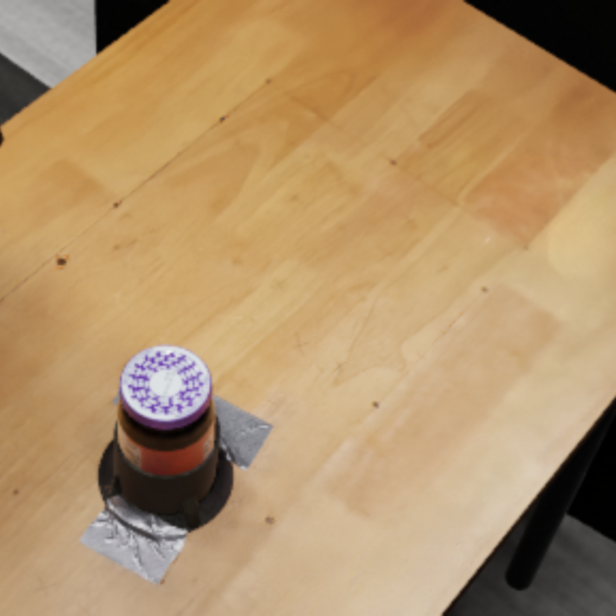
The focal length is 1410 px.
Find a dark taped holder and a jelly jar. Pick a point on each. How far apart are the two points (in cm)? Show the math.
Dark taped holder: pixel (152, 525), depth ≈ 108.2 cm
Jelly jar: pixel (163, 458), depth ≈ 102.2 cm
Difference across the image ≈ 5.9 cm
Depth difference = 108.2 − 102.2 = 6.0 cm
Distance = √(difference across the image² + depth difference²) = √(5.9² + 6.0²) = 8.4 cm
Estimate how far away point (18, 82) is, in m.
2.502
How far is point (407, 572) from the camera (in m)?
1.087
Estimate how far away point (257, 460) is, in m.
1.131
